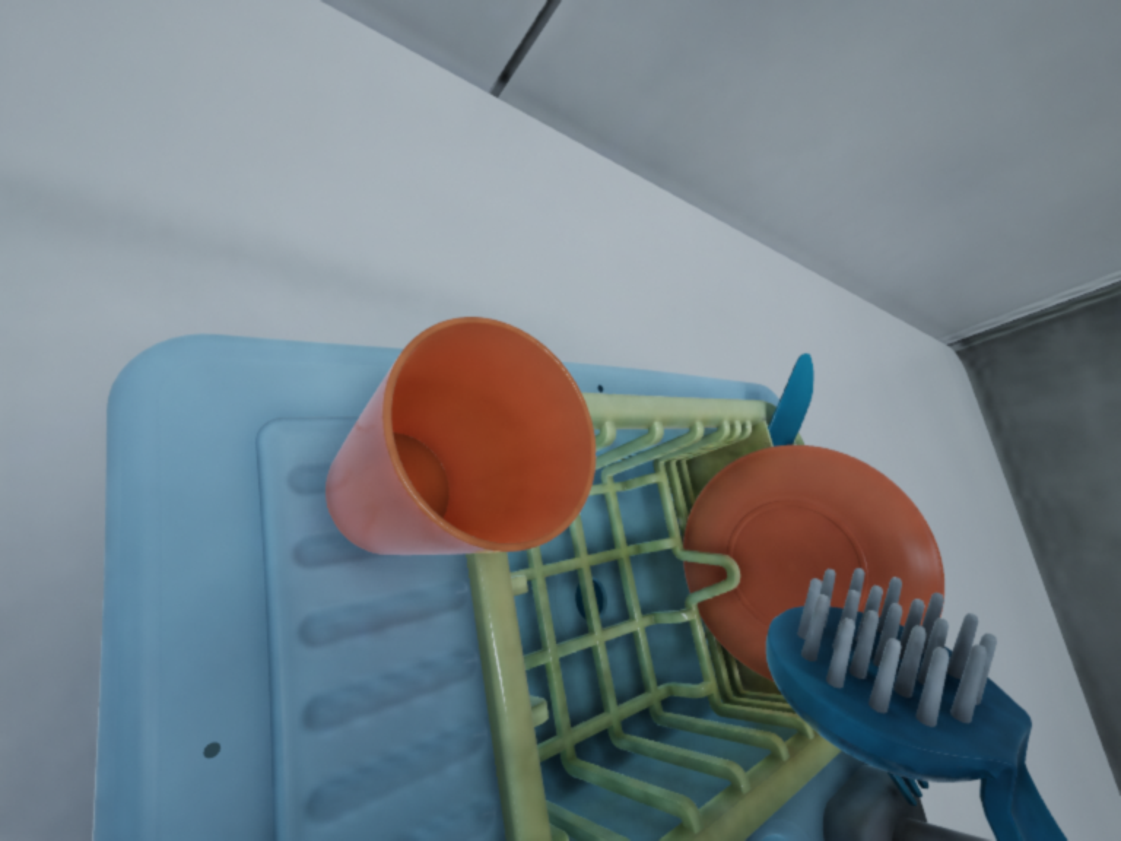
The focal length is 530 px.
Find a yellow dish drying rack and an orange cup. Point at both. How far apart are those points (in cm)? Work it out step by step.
Yellow dish drying rack: pixel (517, 783), depth ~ 11.9 cm
Orange cup: pixel (419, 462), depth ~ 13.2 cm
Offset in the image plane ~ 7.6 cm
Depth offset = 13.2 - 11.9 = 1.3 cm
Distance = sqrt(offset in the image plane**2 + depth offset**2) = sqrt(7.6**2 + 1.3**2) = 7.7 cm
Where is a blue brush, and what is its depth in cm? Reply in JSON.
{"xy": [940, 714], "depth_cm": 8.9}
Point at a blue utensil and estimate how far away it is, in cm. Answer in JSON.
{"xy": [794, 415], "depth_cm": 23.6}
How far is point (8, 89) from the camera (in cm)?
19.5
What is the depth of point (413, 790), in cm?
11.1
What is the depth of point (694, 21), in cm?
33.0
